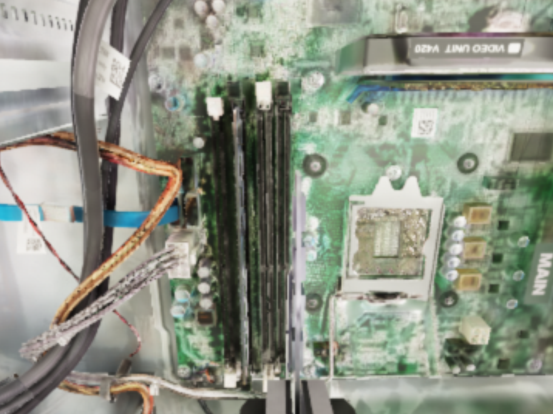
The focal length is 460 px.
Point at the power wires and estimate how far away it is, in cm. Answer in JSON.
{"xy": [64, 332], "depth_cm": 18.9}
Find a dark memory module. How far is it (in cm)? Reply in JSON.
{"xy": [298, 218], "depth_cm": 11.3}
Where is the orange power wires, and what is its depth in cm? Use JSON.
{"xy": [62, 314], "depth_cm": 19.2}
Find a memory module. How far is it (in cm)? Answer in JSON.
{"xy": [238, 206], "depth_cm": 19.6}
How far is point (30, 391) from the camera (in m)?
0.193
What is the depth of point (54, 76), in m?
0.215
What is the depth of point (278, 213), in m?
0.226
